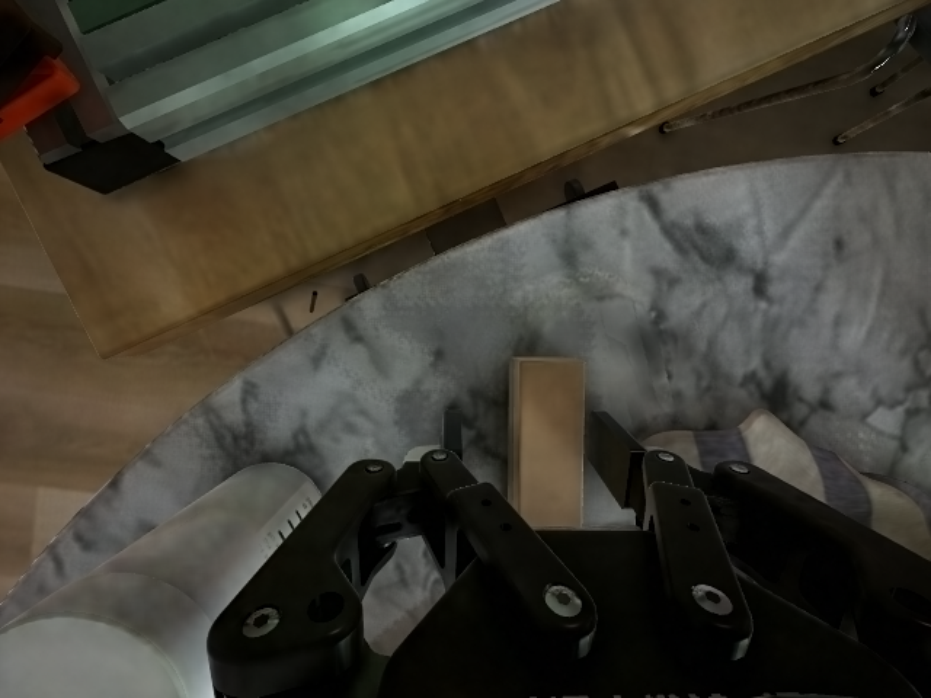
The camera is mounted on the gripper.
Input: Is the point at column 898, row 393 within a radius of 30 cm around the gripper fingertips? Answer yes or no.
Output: Yes
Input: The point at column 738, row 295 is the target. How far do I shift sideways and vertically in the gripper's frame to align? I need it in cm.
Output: The gripper should go 9.9 cm to the right and 5.4 cm up.
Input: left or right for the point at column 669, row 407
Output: I'd say right.
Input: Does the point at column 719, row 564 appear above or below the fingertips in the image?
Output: The point at column 719, row 564 appears below the fingertips in the image.
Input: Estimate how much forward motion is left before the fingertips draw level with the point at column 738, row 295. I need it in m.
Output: About 0.019 m, forward only.
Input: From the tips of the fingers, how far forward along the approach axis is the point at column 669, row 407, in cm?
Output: Around 0.9 cm to go.
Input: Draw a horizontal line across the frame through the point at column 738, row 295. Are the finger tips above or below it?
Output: In the frame, the finger tips are below the point at column 738, row 295.
